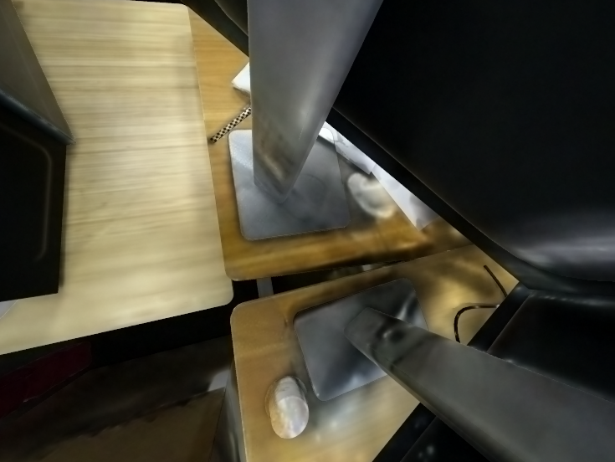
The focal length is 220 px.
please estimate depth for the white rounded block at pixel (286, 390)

approximately 33 centimetres

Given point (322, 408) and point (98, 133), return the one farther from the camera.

point (98, 133)

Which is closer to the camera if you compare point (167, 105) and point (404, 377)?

point (404, 377)

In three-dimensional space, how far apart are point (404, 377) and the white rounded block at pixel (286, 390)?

approximately 19 centimetres

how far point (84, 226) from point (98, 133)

approximately 19 centimetres

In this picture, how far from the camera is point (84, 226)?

approximately 40 centimetres

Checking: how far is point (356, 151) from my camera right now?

approximately 45 centimetres

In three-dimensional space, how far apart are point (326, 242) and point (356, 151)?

approximately 20 centimetres

